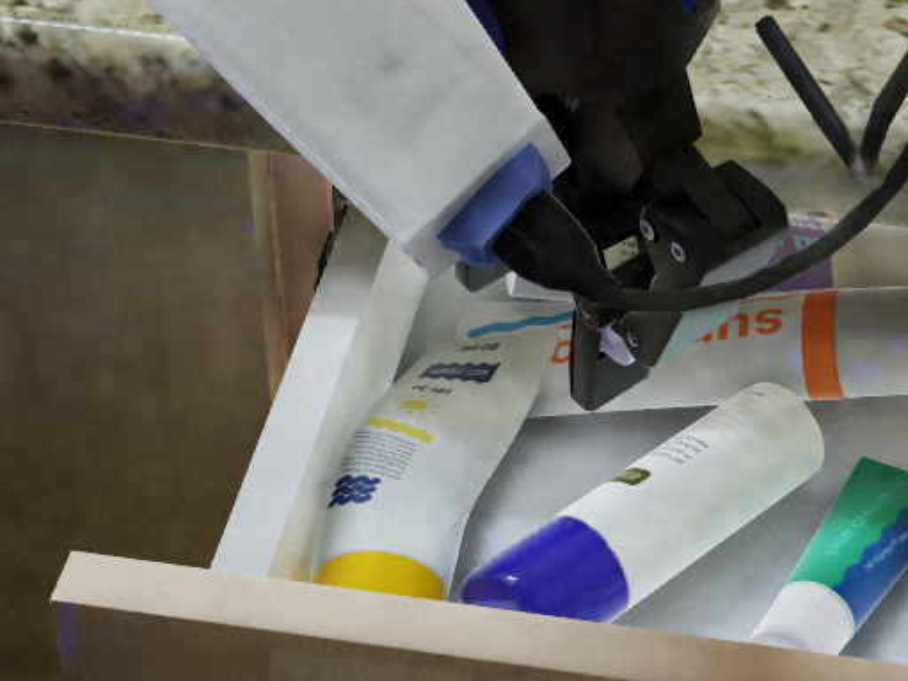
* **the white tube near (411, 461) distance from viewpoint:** 90 centimetres
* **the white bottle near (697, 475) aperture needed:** 3 centimetres
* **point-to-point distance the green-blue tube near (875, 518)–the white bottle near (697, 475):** 6 centimetres
